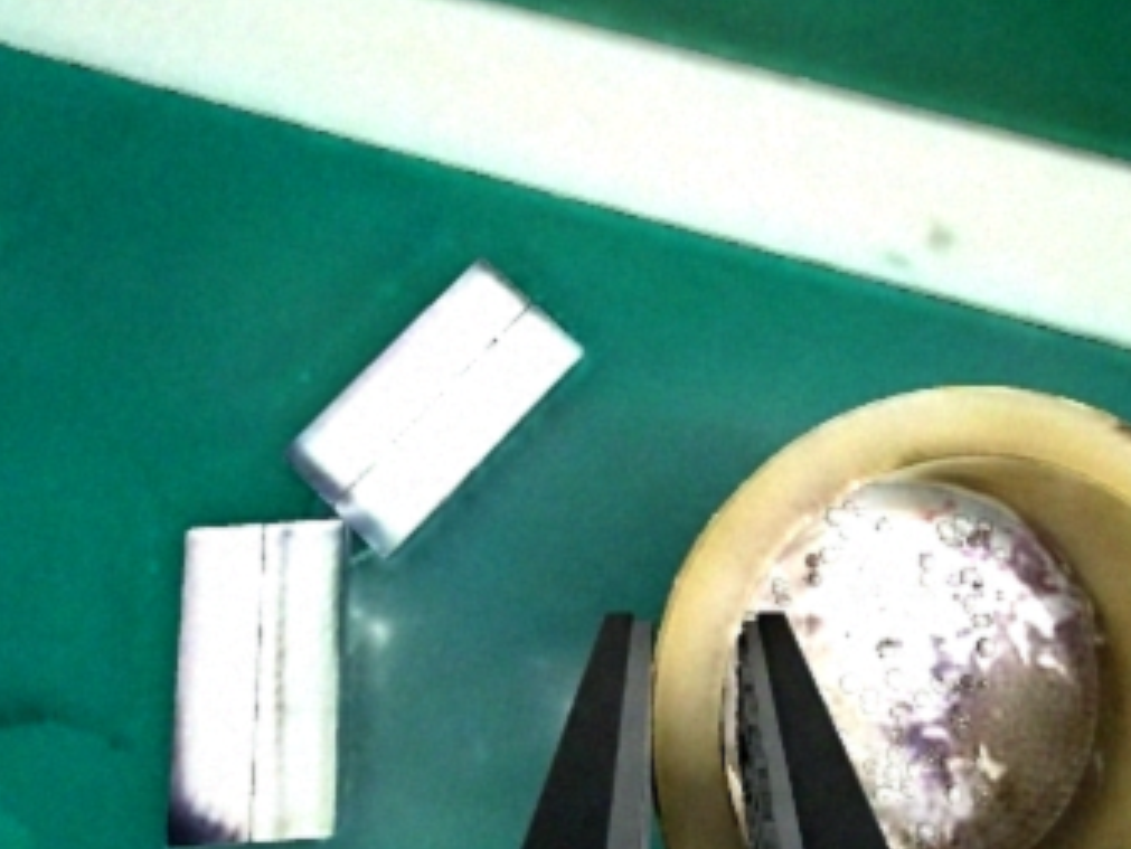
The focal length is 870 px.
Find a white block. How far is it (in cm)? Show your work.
Location: (266, 726)
Opposite edges: (255, 841), (262, 523)
Size in the image = √((262 − 255)² + (841 − 523)²) = 318 px
True size ≈ 6.6 cm
Depth = focal length × true size ÷ size in the image = 870 × 6.6 ÷ 318 = 18.1 cm
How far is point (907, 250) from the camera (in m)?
0.22
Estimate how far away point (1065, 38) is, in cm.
23.7
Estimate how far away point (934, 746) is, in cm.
15.6
